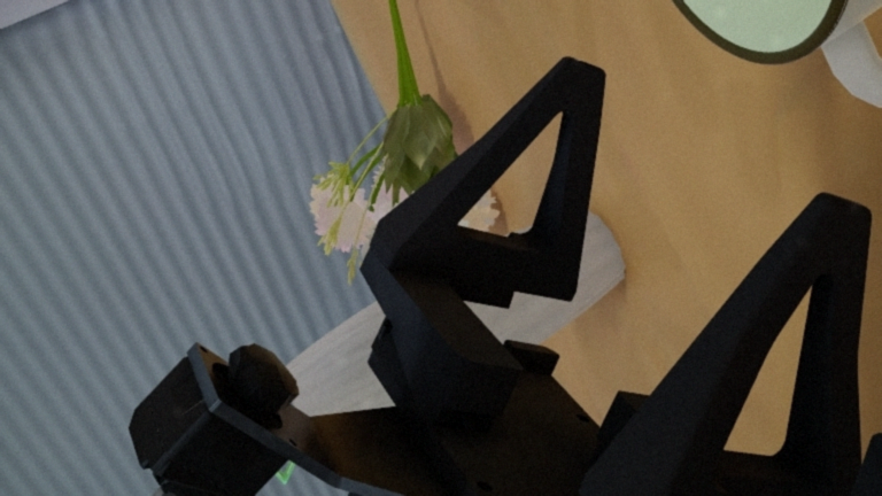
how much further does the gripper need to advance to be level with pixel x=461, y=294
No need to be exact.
~7 in
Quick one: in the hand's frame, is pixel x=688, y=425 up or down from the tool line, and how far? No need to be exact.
down by 2 in
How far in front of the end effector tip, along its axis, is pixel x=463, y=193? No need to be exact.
~7 in
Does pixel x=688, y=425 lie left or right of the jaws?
right
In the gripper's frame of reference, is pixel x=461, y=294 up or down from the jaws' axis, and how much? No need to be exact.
down by 4 in
